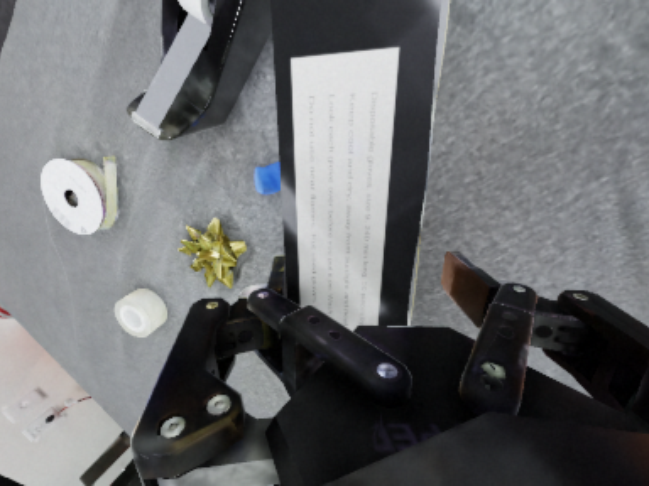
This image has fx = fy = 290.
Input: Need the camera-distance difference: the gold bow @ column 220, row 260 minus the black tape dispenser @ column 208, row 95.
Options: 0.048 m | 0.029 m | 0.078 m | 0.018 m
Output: 0.078 m
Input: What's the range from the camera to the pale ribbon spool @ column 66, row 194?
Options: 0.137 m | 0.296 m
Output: 0.296 m
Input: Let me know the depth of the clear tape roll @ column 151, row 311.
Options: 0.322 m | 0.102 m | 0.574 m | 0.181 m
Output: 0.322 m
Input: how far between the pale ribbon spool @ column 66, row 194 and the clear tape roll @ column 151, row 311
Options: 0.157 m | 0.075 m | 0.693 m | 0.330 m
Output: 0.157 m
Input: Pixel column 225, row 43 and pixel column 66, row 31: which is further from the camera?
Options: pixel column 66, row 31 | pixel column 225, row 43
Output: pixel column 66, row 31
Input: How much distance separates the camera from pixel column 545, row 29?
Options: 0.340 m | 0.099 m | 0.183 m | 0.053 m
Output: 0.183 m
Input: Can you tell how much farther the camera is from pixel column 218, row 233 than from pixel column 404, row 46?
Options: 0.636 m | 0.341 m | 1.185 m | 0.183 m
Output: 0.183 m
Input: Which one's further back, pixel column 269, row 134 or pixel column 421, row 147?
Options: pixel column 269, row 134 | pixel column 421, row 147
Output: pixel column 269, row 134
